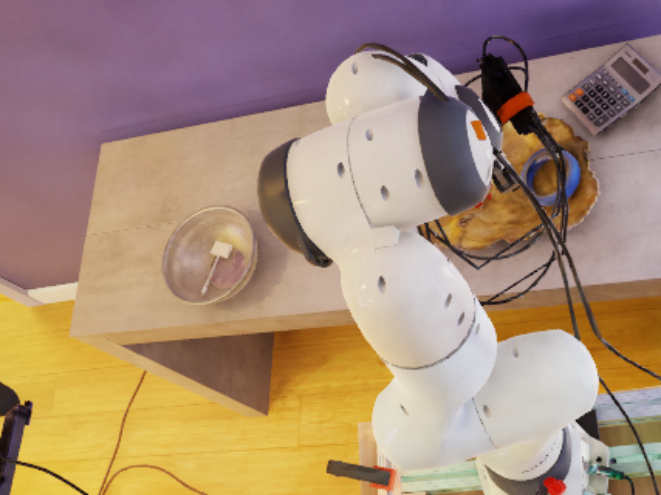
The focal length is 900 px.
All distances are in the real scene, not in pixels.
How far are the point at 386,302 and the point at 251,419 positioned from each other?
1.734m

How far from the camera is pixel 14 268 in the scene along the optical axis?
2668 mm

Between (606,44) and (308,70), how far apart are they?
550 millimetres

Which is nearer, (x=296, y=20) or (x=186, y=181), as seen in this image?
(x=296, y=20)

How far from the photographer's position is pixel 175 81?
175.8cm

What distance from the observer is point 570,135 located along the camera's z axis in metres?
1.479

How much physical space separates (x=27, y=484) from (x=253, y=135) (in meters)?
1.451

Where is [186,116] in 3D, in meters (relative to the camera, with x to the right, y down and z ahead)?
(-0.301, -0.274, 1.877)

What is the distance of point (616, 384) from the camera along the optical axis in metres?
2.083

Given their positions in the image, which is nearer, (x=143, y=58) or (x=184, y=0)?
(x=184, y=0)

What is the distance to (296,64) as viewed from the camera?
1699 mm

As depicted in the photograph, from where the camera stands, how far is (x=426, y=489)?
1.332 metres

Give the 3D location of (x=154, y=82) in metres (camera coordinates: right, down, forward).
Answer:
(-0.347, -0.324, 1.764)

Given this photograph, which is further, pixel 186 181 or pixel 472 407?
pixel 186 181

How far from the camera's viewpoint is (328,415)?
2.346 m

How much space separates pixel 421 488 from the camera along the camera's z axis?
4.382 ft

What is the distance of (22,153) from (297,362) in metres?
0.903
